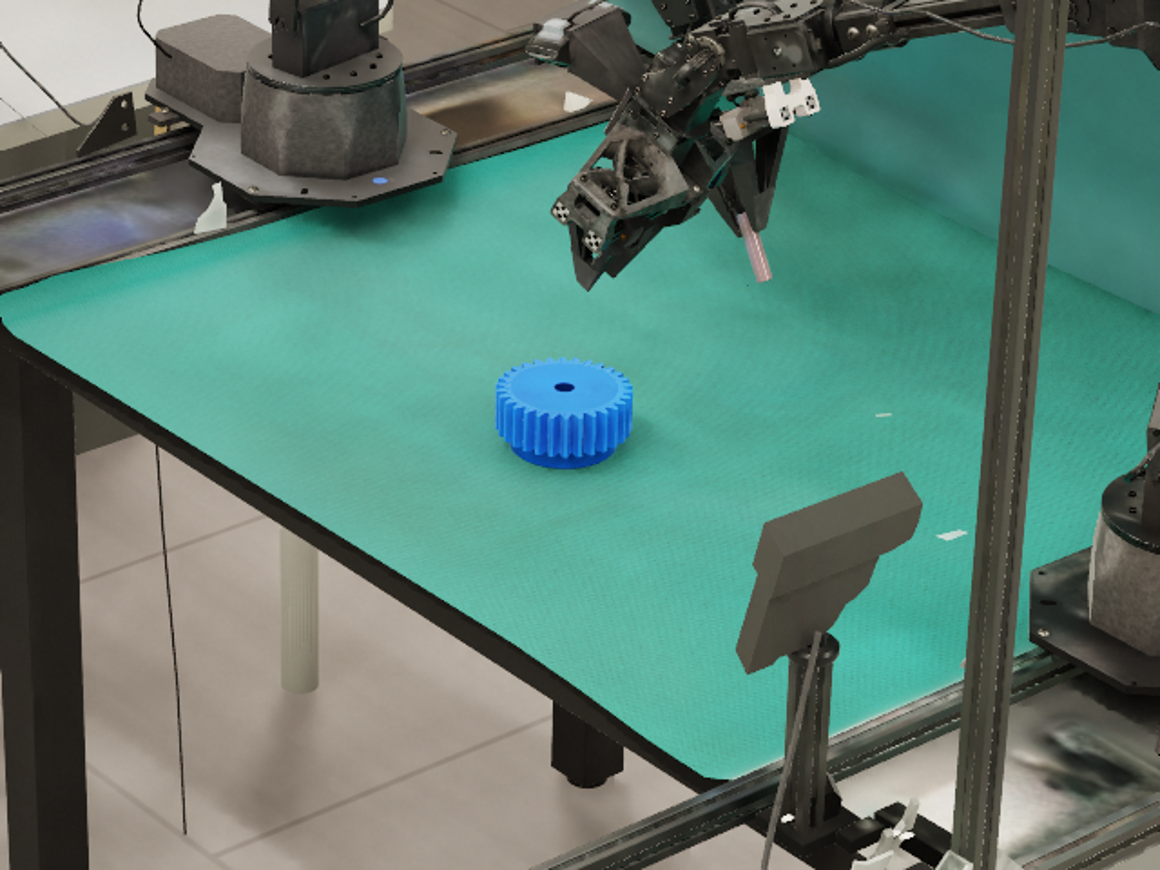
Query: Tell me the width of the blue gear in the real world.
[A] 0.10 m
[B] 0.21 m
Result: A
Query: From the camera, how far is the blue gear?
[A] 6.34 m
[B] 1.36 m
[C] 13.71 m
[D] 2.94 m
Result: D
